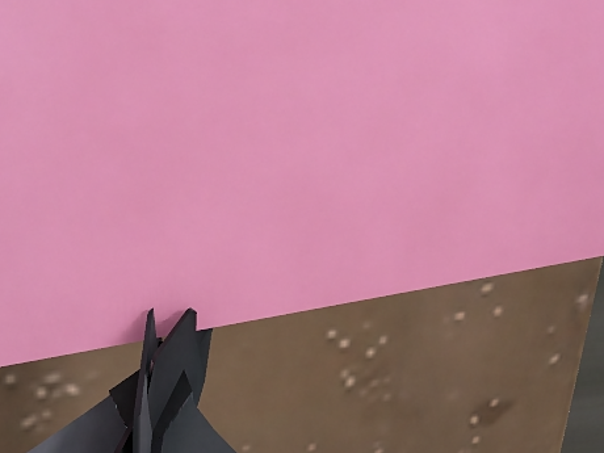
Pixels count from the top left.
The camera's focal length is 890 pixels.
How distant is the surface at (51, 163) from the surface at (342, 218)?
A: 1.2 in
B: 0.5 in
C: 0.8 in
A
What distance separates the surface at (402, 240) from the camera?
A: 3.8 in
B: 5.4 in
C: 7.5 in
A
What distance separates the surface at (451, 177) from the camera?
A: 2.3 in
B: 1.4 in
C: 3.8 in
C
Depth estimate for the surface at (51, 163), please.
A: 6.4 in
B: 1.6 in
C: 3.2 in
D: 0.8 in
C
